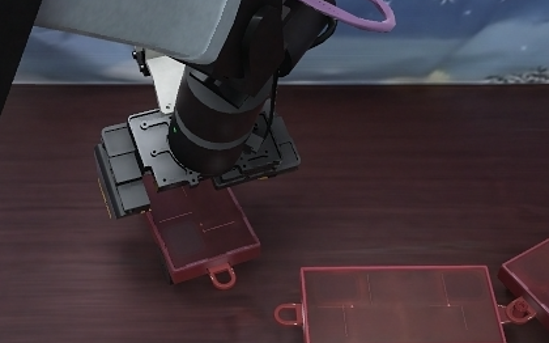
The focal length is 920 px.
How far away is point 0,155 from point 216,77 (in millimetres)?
353

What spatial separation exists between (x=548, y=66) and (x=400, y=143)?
0.18 metres

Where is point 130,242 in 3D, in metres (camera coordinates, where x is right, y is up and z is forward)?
(-0.123, -0.060, 0.779)

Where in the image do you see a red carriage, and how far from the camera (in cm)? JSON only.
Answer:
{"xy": [434, 329], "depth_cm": 68.5}

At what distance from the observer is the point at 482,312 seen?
69.8 cm

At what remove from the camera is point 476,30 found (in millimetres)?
849

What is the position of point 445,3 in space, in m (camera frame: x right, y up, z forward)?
(0.147, 0.145, 0.795)

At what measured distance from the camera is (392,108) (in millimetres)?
910

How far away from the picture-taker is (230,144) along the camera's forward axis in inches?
24.80

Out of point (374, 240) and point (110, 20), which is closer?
point (110, 20)

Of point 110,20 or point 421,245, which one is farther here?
point 421,245

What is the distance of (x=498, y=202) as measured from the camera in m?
0.83

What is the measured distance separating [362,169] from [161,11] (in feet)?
1.43

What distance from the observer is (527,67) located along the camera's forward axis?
935 mm

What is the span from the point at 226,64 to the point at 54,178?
1.171 feet

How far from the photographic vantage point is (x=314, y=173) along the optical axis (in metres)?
0.84

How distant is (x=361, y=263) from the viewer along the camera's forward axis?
0.78m
